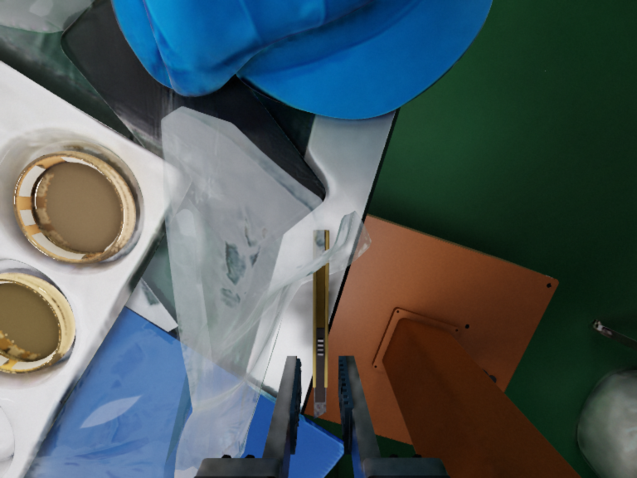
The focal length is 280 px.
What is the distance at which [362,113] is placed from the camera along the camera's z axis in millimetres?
163

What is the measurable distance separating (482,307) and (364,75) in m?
0.73

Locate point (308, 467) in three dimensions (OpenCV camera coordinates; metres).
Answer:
(-0.007, 0.167, 0.206)

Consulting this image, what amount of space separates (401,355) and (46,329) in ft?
1.99

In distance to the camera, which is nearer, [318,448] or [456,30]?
[456,30]

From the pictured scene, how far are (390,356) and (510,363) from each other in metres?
0.34

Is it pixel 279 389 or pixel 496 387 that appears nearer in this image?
pixel 279 389

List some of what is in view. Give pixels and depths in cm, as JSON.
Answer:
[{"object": "thin yellow strip", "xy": [318, 358], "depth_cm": 19.5}]

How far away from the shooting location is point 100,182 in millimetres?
170

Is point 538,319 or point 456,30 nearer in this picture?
point 456,30

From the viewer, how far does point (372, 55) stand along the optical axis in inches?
5.61

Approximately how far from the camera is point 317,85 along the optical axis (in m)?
0.15

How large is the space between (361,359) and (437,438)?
31.3 cm

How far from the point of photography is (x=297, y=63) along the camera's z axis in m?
0.14

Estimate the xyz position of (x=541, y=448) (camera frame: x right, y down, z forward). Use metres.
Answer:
(0.299, 0.281, 0.378)

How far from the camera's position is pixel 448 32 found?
5.70 inches

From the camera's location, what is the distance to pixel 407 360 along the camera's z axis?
1.955 feet

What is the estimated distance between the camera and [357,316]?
2.349 feet
